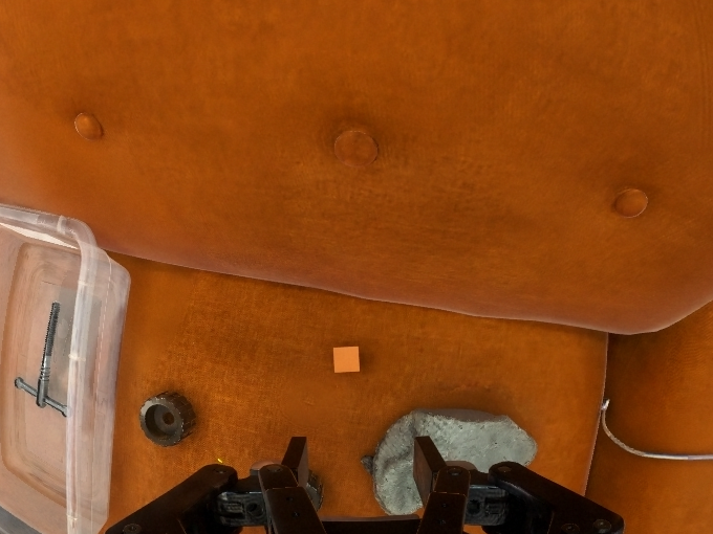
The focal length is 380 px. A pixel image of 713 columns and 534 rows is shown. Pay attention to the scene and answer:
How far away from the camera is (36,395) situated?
36.2 cm

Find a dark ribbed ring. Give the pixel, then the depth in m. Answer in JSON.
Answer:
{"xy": [152, 422], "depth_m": 0.360}

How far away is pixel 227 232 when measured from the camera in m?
0.26

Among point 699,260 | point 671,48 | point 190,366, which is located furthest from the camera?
point 190,366

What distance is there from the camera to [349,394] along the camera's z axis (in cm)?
38.9

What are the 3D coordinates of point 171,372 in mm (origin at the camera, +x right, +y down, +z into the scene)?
(-211, 120, 388)

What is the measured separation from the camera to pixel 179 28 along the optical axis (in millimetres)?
147

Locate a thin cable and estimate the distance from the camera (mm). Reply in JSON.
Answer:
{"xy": [618, 441], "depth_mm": 344}

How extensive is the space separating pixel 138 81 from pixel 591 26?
22.5 centimetres

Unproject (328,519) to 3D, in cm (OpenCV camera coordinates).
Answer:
(-0.8, 7.2, 9.2)

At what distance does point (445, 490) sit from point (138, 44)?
0.24 m

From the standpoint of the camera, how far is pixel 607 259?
0.733 feet

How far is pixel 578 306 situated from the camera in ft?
0.91

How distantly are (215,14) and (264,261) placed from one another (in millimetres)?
193

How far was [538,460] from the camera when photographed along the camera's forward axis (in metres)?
0.38

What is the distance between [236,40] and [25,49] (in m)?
0.16

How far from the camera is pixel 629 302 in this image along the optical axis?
0.26m

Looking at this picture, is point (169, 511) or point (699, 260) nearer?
point (169, 511)

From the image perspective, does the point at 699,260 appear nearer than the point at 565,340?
Yes
